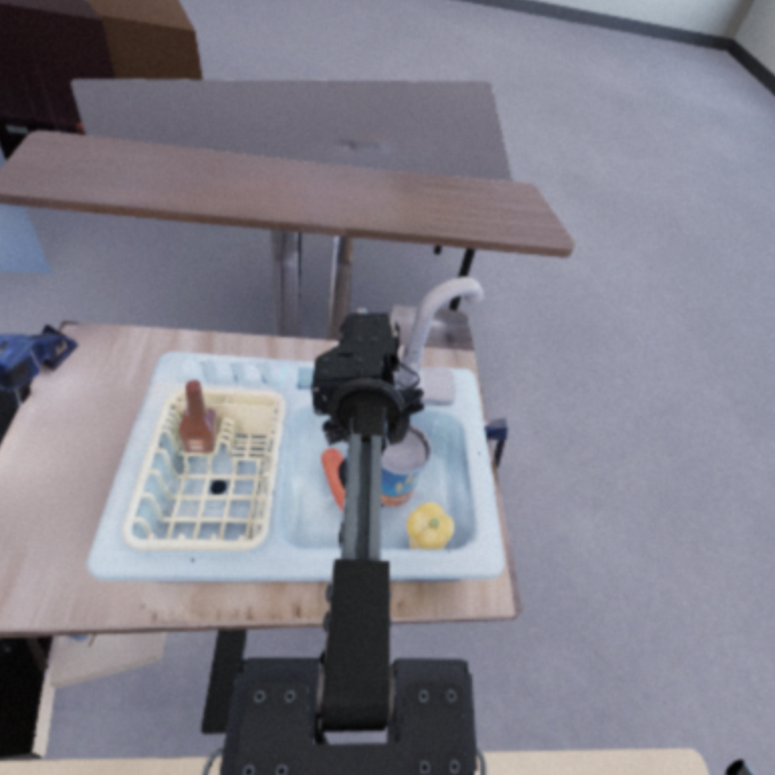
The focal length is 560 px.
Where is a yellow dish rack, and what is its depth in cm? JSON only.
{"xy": [249, 420], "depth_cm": 64.5}
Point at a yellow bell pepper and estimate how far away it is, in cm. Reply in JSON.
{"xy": [428, 523], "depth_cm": 57.1}
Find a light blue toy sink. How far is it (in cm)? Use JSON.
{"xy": [301, 507], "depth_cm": 63.1}
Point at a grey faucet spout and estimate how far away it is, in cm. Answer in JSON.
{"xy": [471, 285], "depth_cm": 61.8}
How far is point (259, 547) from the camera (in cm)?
54.0
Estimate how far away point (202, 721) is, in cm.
101.8
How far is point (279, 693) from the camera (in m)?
0.228
